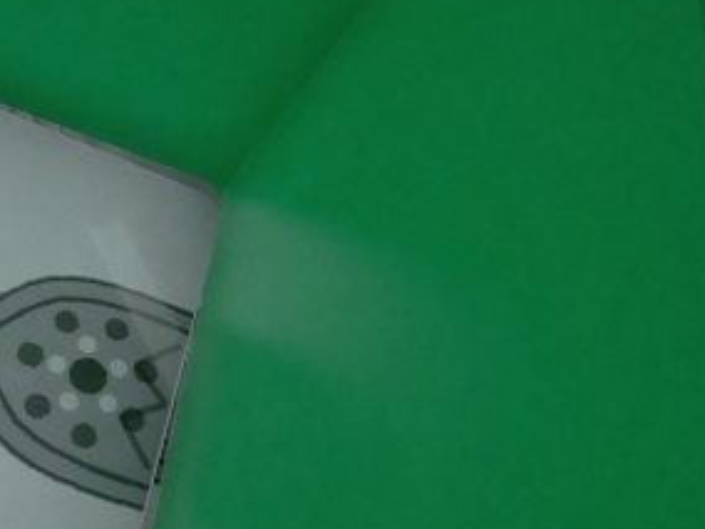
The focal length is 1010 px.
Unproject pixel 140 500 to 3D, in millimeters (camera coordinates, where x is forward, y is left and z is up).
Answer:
(98, 21, -23)

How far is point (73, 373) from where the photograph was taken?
10.0 centimetres

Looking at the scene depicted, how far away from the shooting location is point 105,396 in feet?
0.331

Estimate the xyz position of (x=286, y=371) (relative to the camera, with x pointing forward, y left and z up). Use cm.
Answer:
(8.2, 0.5, -0.8)

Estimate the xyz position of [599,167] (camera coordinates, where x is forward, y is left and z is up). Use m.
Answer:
(0.052, -0.012, 0.005)

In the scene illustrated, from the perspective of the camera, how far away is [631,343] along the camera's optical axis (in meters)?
0.046

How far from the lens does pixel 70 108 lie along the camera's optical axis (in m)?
0.113

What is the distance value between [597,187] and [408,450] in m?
0.019

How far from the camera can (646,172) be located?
0.160 ft

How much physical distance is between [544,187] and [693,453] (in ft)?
0.064

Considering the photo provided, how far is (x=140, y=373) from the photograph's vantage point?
104 mm

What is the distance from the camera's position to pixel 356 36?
0.315ft

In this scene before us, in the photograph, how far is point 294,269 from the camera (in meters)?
0.089

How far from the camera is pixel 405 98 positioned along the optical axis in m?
0.079
